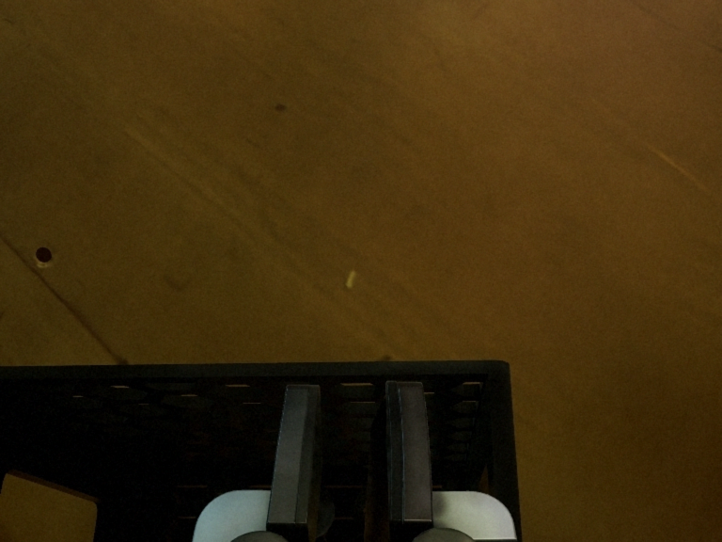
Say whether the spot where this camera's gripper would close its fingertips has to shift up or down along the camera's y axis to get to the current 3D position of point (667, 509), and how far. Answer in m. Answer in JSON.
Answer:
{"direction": "down", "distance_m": 0.059}

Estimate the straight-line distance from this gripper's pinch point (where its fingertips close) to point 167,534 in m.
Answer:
0.17

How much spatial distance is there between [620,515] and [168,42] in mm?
316

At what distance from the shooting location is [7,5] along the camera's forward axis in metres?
0.42

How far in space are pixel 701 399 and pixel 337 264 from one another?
16.1 centimetres

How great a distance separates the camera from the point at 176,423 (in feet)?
0.76

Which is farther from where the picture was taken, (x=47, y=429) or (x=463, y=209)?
(x=463, y=209)

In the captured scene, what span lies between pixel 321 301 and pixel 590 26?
0.20 metres

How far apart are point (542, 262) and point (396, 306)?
2.66 inches

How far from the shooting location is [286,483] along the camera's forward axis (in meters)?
0.13

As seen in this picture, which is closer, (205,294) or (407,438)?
(407,438)

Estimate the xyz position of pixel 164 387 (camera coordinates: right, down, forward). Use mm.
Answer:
(-50, 29, 190)

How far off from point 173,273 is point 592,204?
19.3cm

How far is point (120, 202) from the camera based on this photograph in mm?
362

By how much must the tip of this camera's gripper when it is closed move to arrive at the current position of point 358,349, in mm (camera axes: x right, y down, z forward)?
(0, 2, 164)

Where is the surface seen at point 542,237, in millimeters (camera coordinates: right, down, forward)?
(81, -15, 335)

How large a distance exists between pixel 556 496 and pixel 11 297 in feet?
0.83

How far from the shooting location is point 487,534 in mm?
121

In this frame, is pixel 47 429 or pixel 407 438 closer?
pixel 407 438

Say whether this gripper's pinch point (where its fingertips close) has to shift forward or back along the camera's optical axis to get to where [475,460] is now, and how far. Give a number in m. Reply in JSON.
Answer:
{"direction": "forward", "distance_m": 0.069}

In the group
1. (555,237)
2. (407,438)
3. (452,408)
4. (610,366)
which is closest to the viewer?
(407,438)

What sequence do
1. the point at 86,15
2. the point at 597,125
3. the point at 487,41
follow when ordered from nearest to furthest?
1. the point at 597,125
2. the point at 487,41
3. the point at 86,15

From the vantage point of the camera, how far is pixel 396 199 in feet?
1.15

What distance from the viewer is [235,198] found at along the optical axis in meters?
0.36

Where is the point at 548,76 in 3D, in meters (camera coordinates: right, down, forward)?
(0.093, -0.096, 0.371)

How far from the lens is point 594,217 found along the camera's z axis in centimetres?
33.7

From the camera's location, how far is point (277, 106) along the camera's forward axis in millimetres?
378
